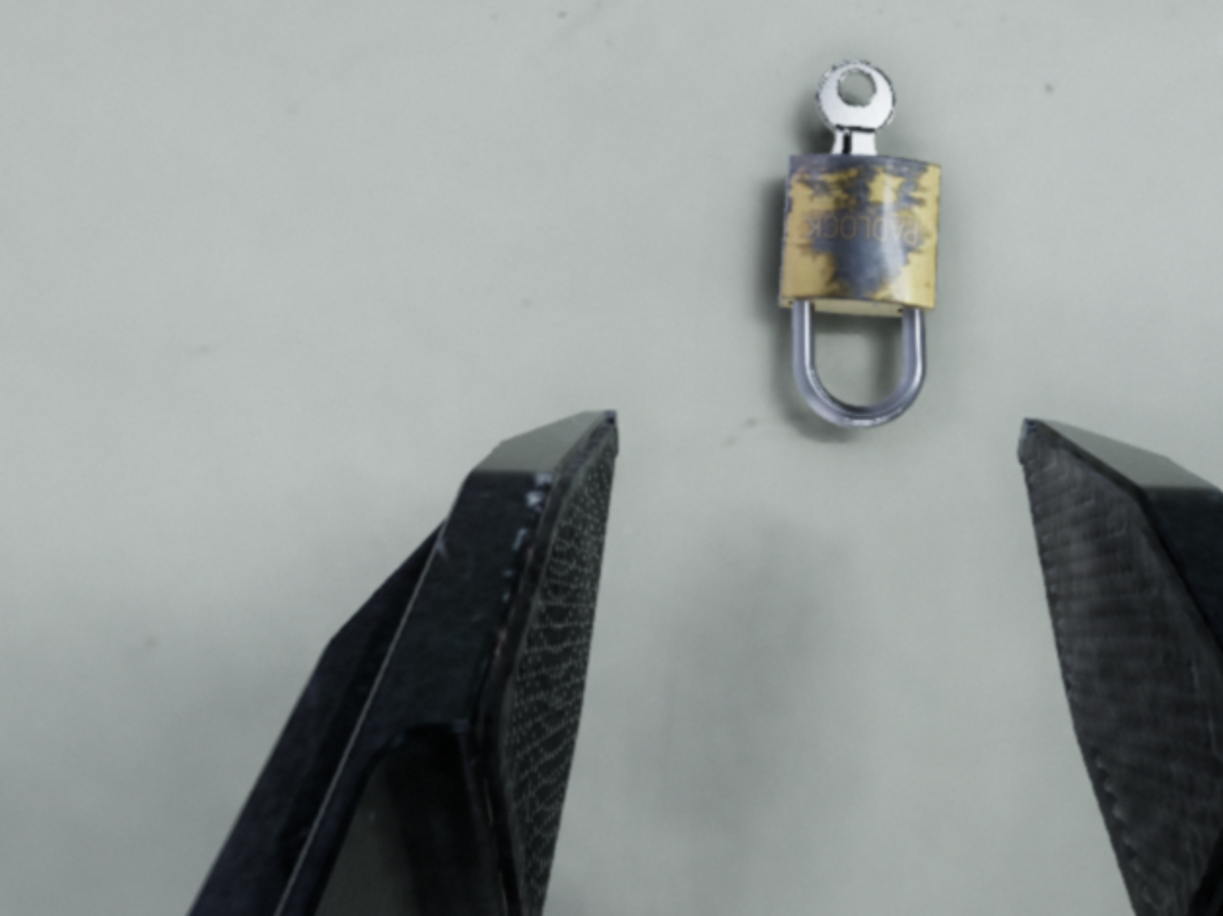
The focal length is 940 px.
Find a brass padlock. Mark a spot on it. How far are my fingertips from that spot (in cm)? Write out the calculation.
Where the fingertips would meet: at (820, 432), depth: about 10.9 cm
Brass padlock: at (873, 207), depth: about 14.7 cm
Forward = object depth - fingertip depth = 14.7 - 10.9 = 3.8 cm
Right of the fingertips: about 1.1 cm
Down from the fingertips: about -3.2 cm
Distance = sqrt(forward^2 + right^2 + down^2) = sqrt(3.8^2 + 1.1^2 + (-3.2)^2) = 5.1 cm
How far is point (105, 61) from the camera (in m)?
0.155
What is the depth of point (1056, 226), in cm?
16.1
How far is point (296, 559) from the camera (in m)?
0.145
